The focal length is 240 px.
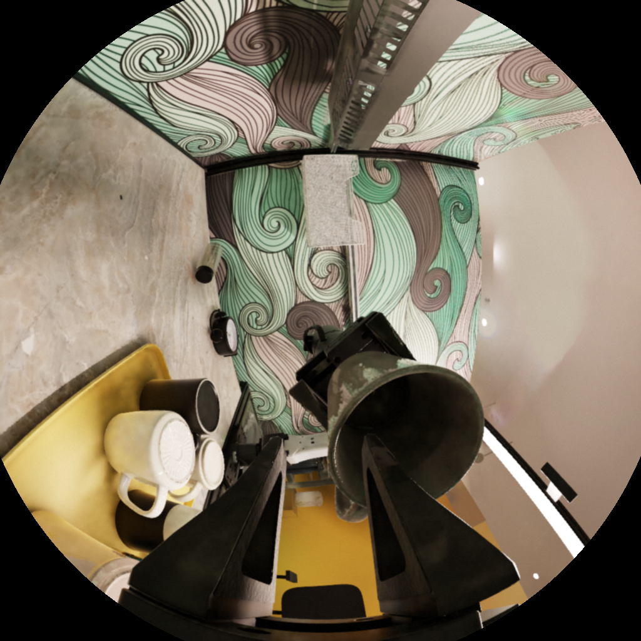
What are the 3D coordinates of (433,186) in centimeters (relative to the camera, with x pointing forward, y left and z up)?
(67.1, -38.8, 46.1)

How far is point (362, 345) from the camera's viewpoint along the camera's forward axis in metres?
0.238

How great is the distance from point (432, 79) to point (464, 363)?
0.980m

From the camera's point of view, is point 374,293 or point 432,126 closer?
point 432,126

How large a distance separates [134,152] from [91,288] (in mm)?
236

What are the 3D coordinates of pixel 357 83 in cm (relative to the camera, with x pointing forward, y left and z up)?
(16.1, -3.8, 24.8)

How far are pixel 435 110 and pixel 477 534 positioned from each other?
654 millimetres

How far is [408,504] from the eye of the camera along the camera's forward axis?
0.046 metres

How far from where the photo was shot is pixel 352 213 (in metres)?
0.654

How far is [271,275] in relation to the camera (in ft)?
2.370

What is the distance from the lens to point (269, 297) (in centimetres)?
74.2

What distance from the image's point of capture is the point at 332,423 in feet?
0.338

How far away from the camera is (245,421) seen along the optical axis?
0.711m

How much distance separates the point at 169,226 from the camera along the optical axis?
37.9 centimetres

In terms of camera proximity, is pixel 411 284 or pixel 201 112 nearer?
pixel 201 112

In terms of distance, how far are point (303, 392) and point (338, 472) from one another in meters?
0.121

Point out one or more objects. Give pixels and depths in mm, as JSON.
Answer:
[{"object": "round clock", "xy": [221, 332], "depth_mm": 552}, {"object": "translucent container", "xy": [209, 258], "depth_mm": 505}, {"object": "white mug", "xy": [161, 444], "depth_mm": 180}]

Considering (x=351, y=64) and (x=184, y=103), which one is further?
(x=184, y=103)
